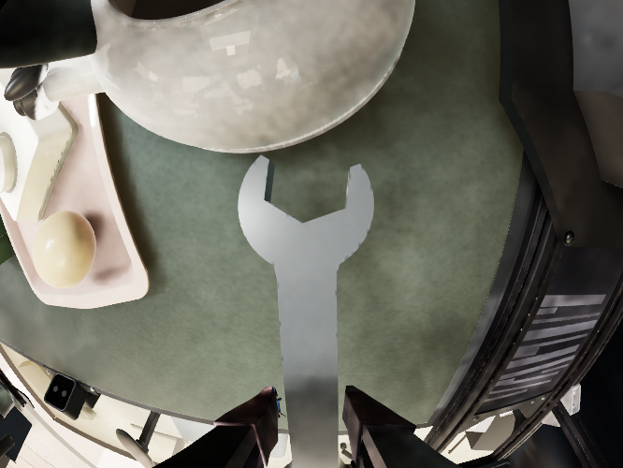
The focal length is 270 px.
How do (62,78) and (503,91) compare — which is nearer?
(62,78)

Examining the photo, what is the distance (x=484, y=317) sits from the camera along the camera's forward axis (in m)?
0.15

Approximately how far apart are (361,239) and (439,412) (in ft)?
0.74

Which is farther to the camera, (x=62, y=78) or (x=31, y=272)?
(x=31, y=272)

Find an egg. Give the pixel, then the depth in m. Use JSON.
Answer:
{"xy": [56, 266], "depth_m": 0.094}

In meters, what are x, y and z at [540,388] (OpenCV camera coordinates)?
(0.260, 0.175, 0.199)

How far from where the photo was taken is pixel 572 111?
74mm

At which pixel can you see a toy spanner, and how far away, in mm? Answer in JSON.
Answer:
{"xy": [268, 228], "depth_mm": 85}

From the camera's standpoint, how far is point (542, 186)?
95mm

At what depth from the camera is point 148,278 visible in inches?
5.21

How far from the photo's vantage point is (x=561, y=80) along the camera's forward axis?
0.226 ft

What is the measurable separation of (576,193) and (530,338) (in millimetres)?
140

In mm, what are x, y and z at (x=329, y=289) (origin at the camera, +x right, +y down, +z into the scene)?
(6, 17, 84)

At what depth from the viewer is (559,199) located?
0.294ft

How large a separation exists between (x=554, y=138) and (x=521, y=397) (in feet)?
0.93

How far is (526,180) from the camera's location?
117 millimetres

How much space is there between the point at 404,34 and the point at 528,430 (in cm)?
44.2

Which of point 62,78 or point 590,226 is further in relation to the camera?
point 590,226

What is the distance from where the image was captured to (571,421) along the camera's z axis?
6.07 inches
